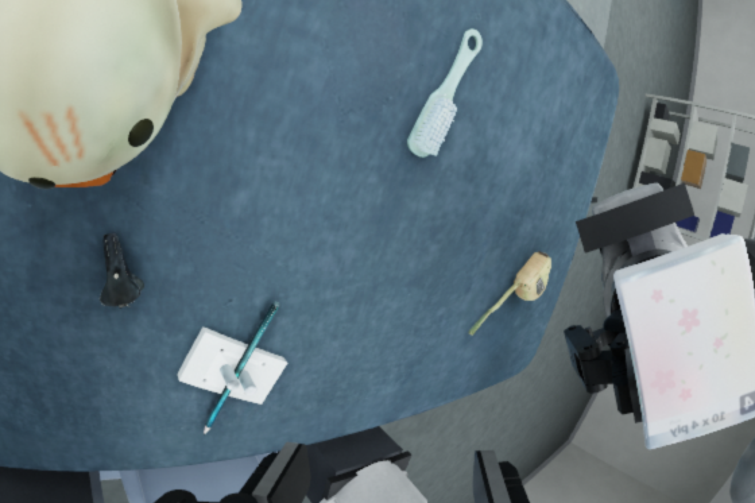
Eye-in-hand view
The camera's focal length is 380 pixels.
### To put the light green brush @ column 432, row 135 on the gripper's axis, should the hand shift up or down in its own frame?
Up.

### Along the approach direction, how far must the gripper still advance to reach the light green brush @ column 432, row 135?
261 millimeters.

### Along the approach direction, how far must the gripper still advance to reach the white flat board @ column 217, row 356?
174 millimeters.

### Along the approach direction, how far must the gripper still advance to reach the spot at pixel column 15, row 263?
37 millimeters.

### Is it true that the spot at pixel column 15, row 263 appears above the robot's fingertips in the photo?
Yes.

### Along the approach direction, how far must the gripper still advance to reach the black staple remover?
81 millimeters.

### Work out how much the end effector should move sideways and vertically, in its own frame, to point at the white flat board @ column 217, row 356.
177 millimeters left, then 30 millimeters down.

